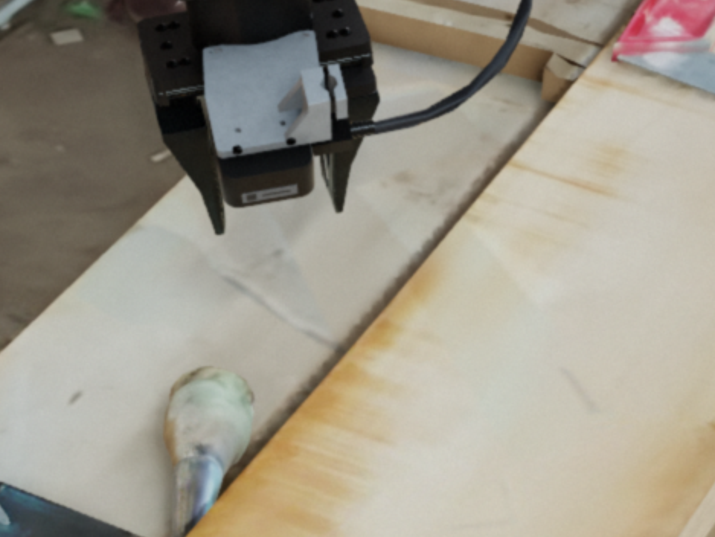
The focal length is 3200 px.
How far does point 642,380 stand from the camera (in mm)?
1533

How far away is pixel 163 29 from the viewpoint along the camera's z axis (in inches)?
58.89

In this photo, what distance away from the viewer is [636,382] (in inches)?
60.32

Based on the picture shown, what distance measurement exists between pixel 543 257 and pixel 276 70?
0.236 meters

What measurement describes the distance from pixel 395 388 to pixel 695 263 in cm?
19.0

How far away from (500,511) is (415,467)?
48mm

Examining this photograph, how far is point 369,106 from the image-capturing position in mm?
1479

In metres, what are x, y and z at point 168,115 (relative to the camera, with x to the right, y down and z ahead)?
(-0.087, -0.071, 1.481)

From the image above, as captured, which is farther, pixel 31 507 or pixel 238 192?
pixel 31 507

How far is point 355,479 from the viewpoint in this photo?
4.800ft

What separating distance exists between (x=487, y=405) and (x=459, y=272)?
106 millimetres

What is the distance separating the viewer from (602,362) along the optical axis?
1.544 m

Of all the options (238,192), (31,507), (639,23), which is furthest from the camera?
(639,23)

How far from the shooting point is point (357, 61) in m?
1.473

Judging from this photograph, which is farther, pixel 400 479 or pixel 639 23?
pixel 639 23

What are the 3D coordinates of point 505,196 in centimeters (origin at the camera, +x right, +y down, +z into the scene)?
(7.6, -3.7, 165.4)

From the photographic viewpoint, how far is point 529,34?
184.1cm
